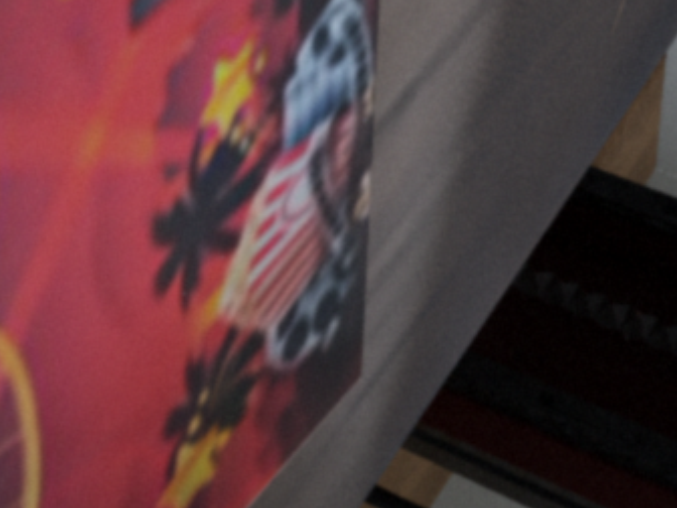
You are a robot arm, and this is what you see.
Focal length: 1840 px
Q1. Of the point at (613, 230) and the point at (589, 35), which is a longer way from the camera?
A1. point at (613, 230)

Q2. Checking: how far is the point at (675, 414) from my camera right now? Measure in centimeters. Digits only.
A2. 81.0

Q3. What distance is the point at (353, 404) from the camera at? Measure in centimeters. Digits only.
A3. 25.2

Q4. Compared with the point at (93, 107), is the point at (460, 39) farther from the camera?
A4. Yes.

